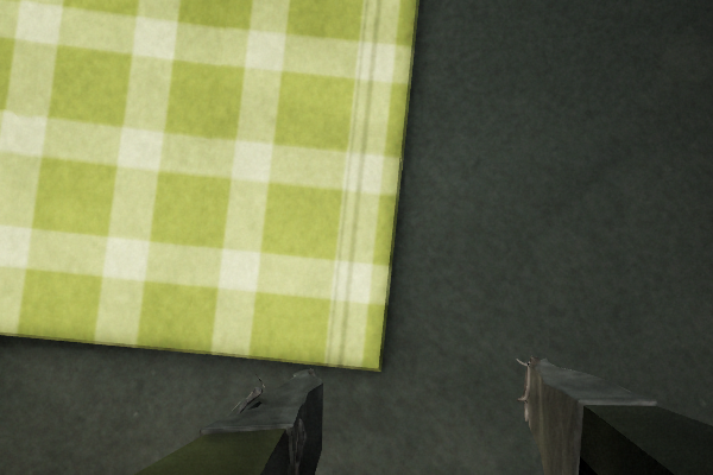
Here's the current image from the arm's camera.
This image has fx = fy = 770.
The planar move that aligns the end effector with the spot at 220,381 is 6.2 centimeters to the left and 7.9 centimeters down.
The distance separating the spot at 281,291 from the fingertips is 13.5 centimeters.
Measured along the approach axis, the fingertips are short of the spot at 220,381 by 10.8 centimeters.
Right now, the spot at 458,179 is 14.8 centimeters from the gripper tips.
